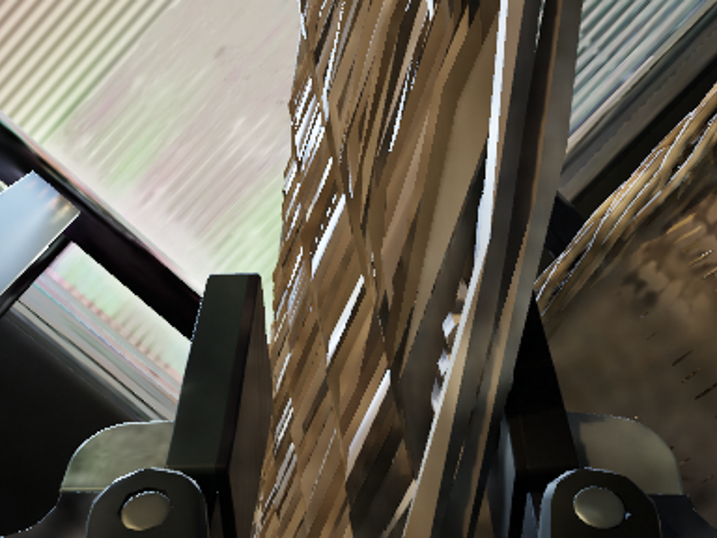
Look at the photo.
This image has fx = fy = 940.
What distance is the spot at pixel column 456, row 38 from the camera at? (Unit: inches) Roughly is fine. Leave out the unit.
5
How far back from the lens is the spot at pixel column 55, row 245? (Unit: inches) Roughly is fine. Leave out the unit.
63
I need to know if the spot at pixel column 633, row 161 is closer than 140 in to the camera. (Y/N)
Y
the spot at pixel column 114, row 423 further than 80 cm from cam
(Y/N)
Y
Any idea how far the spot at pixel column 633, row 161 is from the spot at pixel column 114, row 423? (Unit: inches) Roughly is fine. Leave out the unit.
43
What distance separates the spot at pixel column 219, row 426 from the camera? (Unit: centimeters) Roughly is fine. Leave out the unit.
11
